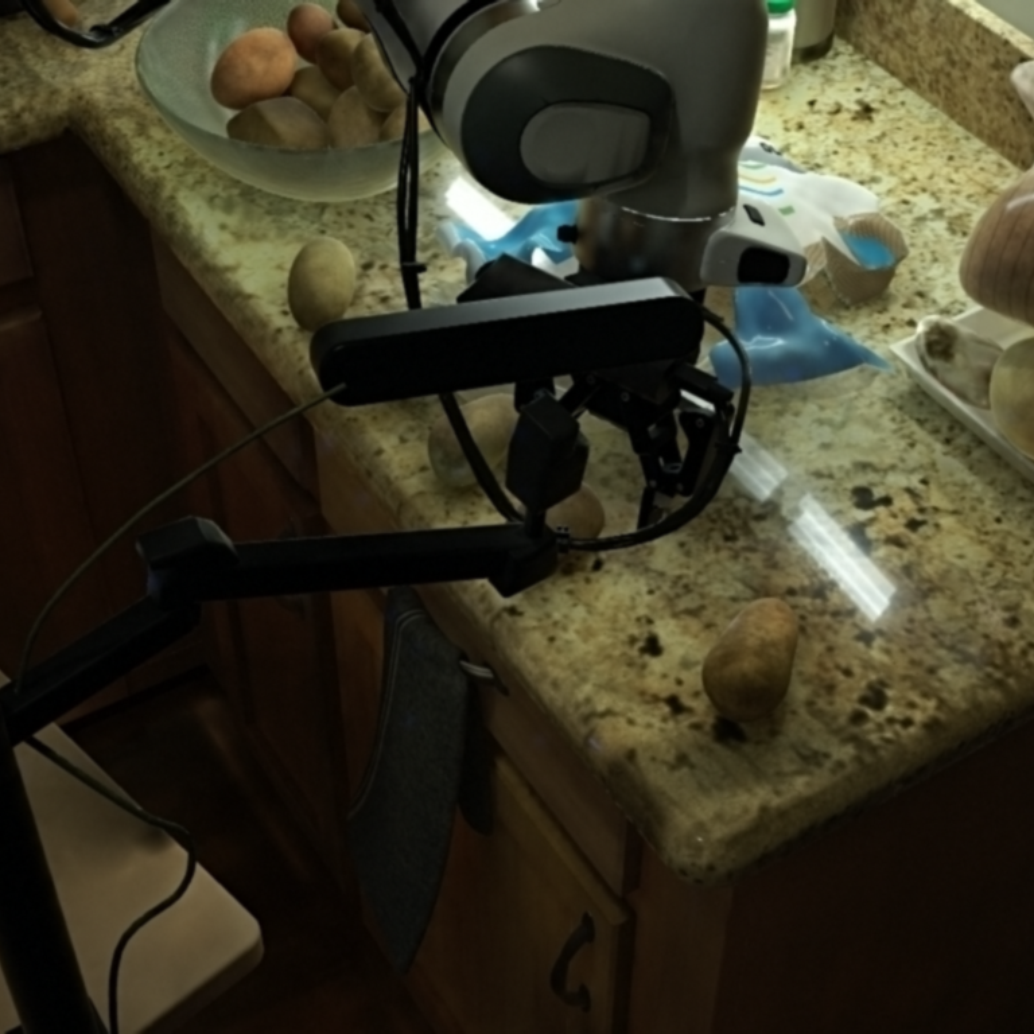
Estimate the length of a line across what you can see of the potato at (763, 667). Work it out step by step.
True span ≈ 5.2 cm
Edge pixels: (722, 634), (788, 687)
Apparent span = √((788 - 722)² + (687 - 634)²) = 85 px
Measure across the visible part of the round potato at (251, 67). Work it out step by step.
True span ≈ 7.5 cm
Edge pixels: (210, 83), (295, 52)
Apparent span = √((295 - 210)² + (83 - 52)²) = 90 px
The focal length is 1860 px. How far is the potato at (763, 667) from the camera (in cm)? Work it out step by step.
Distance = focal length × true span / apparent span = 1860 × 5.2 / 85 = 113.8 cm
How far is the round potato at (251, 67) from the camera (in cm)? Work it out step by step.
Distance = focal length × true span / apparent span = 1860 × 7.5 / 90 = 155.0 cm
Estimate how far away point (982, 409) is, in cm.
133.4
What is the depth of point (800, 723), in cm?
112.7
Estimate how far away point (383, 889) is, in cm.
146.5
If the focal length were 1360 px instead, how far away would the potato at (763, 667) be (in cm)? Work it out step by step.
Distance = focal length × true span / apparent span = 1360 × 5.2 / 85 = 83.2 cm
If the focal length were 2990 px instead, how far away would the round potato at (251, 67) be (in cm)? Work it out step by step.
Distance = focal length × true span / apparent span = 2990 × 7.5 / 90 = 249.2 cm
